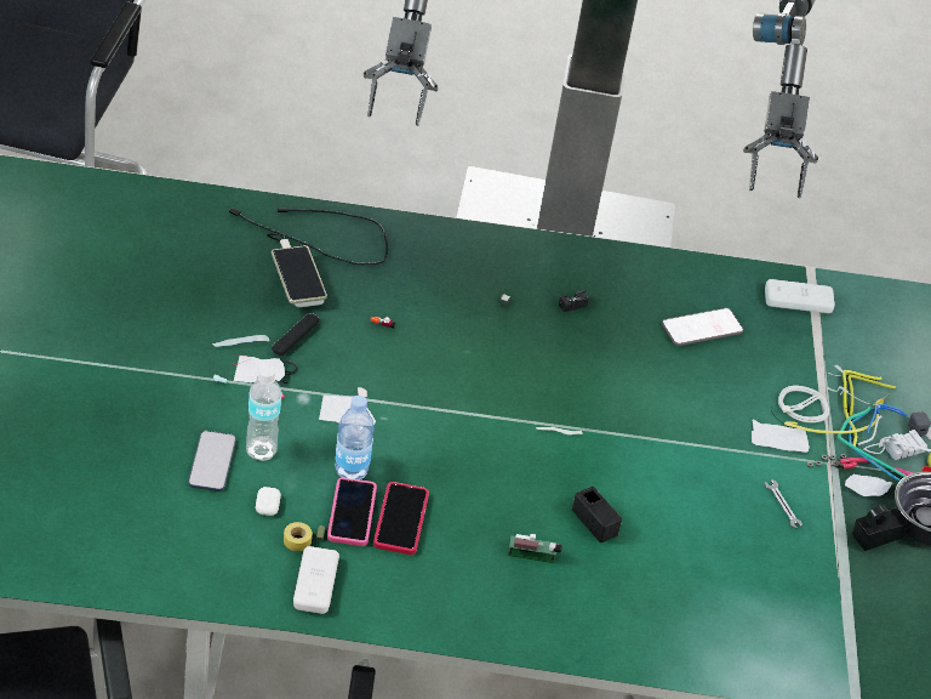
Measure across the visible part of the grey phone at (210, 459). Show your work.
True size ~ 7.2 cm
Opposite edges: (195, 456), (230, 465)
Size in pixels = sqrt((230 - 195)**2 + (465 - 456)**2) = 36 px
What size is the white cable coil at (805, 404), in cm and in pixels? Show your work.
True size ~ 10.8 cm
Opposite edges: (778, 404), (827, 404)
Size in pixels = 827 - 778 = 49 px
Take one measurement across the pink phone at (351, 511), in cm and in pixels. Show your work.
True size ~ 7.8 cm
Opposite edges: (332, 508), (372, 515)
Size in pixels = sqrt((372 - 332)**2 + (515 - 508)**2) = 41 px
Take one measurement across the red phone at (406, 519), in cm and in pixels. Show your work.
True size ~ 8.3 cm
Opposite edges: (380, 513), (422, 523)
Size in pixels = sqrt((422 - 380)**2 + (523 - 513)**2) = 43 px
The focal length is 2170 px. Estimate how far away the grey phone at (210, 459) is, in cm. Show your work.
Distance from the camera = focal length * true size / size in pixels = 2170 * 7.2 / 36 = 434.0 cm
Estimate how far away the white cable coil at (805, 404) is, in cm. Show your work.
Distance from the camera = focal length * true size / size in pixels = 2170 * 10.8 / 49 = 478.3 cm
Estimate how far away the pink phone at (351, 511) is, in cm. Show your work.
Distance from the camera = focal length * true size / size in pixels = 2170 * 7.8 / 41 = 412.8 cm
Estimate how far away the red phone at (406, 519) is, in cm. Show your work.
Distance from the camera = focal length * true size / size in pixels = 2170 * 8.3 / 43 = 418.9 cm
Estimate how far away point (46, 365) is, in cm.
439.1
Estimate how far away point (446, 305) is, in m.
4.664
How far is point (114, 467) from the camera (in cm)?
421.4
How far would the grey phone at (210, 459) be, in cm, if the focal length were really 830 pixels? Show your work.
Distance from the camera = focal length * true size / size in pixels = 830 * 7.2 / 36 = 166.0 cm
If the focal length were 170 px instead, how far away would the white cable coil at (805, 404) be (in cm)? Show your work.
Distance from the camera = focal length * true size / size in pixels = 170 * 10.8 / 49 = 37.5 cm
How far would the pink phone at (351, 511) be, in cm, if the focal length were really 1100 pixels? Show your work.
Distance from the camera = focal length * true size / size in pixels = 1100 * 7.8 / 41 = 209.3 cm
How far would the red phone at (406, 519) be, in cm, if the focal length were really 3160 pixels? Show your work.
Distance from the camera = focal length * true size / size in pixels = 3160 * 8.3 / 43 = 610.0 cm
